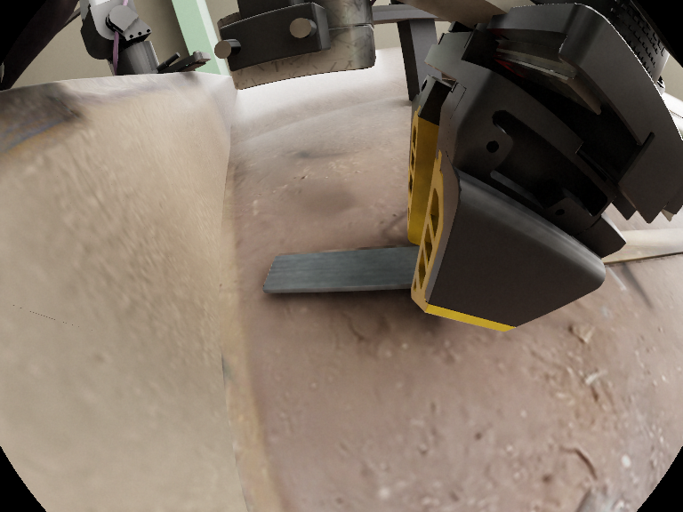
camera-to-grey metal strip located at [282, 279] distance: 12.9 centimetres
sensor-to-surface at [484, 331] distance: 9.3 centimetres
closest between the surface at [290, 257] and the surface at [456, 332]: The surface at [456, 332]
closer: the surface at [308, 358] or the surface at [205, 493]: The surface at [205, 493]
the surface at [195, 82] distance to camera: 28.1 centimetres
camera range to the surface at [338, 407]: 8.5 centimetres
